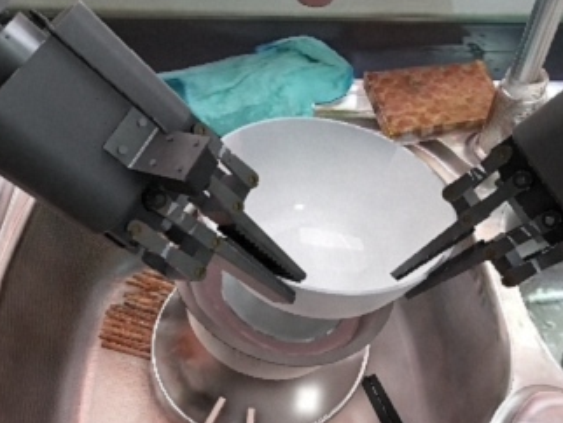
**Question:** What distance is pixel (556, 20) from the camera at? Round it.
**Answer:** The camera is 44 cm from pixel (556, 20).

**Question:** Which one is closer to the lens, pixel (20, 79) or the black utensils at pixel (373, 394), in this image?
**Answer:** Looks like pixel (20, 79).

**Question:** Could you check which is nearer to the camera, pixel (63, 93) or pixel (88, 298)?
**Answer:** The nearer one is pixel (63, 93).

**Question:** Give me the range from the camera to pixel (2, 332). Round it.
**Answer:** About 49 cm.

**Question:** What distance separates pixel (151, 406) from the camera? Round it.
**Answer:** Roughly 58 cm.

